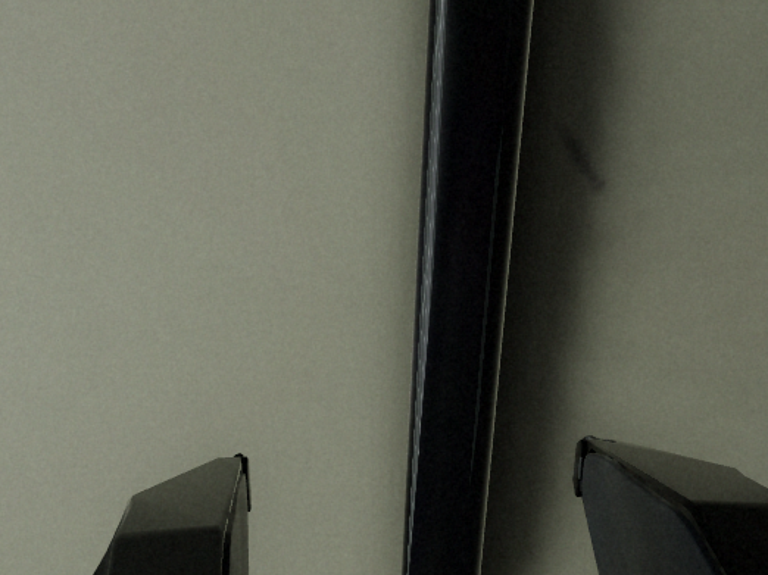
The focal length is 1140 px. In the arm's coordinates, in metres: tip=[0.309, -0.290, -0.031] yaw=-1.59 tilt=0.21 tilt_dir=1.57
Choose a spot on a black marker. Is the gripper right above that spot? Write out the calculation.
Black marker: at (493, 43)
Spot straight below the gripper: (416, 359)
Offset right in the picture ≈ 0.006 m
Offset up in the picture ≈ 0.035 m
Picture right, in the arm's axes = (cos(yaw), sin(yaw)) = (cos(-1.59), sin(-1.59)) = (-0.019, -1.000)
Picture up, in the arm's axes = (-sin(yaw), cos(yaw)) = (1.000, -0.019)
Move = offset right * picture right + offset up * picture up = 0.006 * (-0.019, -1.000) + 0.035 * (1.000, -0.019) = (0.035, -0.007) m
Target = tip + move = (0.309, -0.290) + (0.035, -0.007) = (0.344, -0.297) m
Distance to move = sqrt(0.035^2 + (-0.007)^2) = 0.036 m
Lined up (within 0.02 m)? 0.036 >= 0.02, so no
